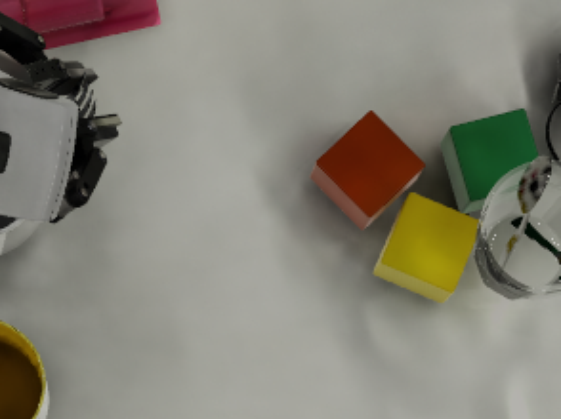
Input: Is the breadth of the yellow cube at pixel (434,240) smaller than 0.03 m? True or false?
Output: False.
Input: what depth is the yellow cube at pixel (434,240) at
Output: Around 1.65 m.
